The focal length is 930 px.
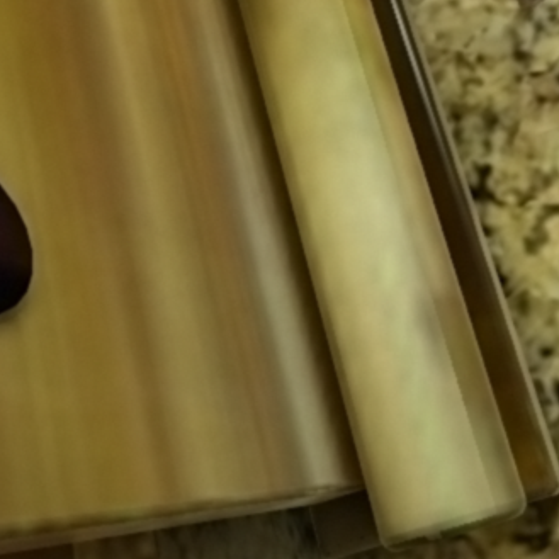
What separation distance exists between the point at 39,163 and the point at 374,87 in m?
0.109

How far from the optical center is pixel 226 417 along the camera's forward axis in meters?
0.209

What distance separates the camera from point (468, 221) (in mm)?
272

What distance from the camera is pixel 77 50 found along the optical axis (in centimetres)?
20.8

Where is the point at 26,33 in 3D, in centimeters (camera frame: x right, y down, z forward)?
(-5.1, -5.0, 19.4)

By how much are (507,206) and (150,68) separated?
121 mm

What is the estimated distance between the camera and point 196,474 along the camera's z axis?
0.191 m

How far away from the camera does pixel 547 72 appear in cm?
29.0

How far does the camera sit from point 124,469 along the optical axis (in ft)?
0.565

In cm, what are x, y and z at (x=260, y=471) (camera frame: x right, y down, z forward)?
(-0.4, 4.3, 21.4)

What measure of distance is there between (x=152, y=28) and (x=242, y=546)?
0.135 metres

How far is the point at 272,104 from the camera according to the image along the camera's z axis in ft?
0.877

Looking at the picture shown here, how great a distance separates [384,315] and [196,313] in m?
0.051

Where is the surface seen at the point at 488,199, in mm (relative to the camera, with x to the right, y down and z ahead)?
(67, -26, 291)

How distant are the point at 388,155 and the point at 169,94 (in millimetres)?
60

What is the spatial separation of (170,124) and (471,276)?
0.097m

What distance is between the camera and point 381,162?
0.815 ft

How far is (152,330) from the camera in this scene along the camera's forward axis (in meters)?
0.195

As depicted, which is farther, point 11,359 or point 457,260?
point 457,260
